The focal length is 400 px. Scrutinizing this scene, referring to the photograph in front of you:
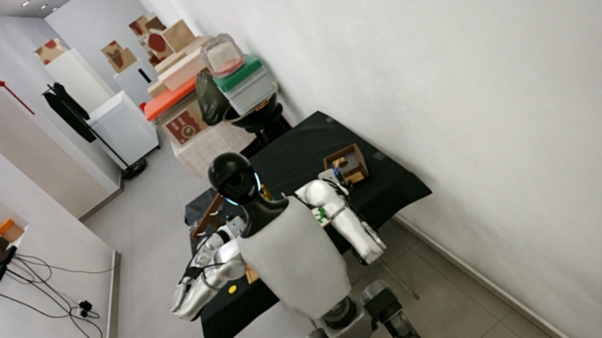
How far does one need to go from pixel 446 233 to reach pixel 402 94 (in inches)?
32.12

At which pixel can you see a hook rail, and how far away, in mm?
(216, 202), 1519 mm

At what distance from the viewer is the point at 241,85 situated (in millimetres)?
2449

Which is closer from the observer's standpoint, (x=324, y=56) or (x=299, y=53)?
(x=324, y=56)

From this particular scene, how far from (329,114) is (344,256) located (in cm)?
86.6

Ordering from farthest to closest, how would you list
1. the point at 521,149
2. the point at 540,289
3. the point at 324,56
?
the point at 324,56
the point at 540,289
the point at 521,149

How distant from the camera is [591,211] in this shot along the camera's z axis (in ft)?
2.757

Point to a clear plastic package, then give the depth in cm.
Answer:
[222,56], 238.4 cm

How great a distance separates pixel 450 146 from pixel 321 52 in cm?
64.8

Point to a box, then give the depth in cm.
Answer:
(245,100), 249.0 cm

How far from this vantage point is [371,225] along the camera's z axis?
1.055m

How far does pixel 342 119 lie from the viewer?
76.45 inches

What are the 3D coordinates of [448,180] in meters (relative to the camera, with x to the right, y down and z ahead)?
(0.495, 0.037, 1.354)

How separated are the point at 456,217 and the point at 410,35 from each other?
821 millimetres

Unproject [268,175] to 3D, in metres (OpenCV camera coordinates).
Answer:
(-0.156, 0.031, 1.953)

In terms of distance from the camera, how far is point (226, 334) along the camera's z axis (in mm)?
1421

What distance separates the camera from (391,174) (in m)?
1.468

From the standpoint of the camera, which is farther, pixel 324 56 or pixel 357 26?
pixel 324 56

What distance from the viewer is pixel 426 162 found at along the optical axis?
4.623 ft

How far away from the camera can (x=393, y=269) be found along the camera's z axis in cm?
212.1
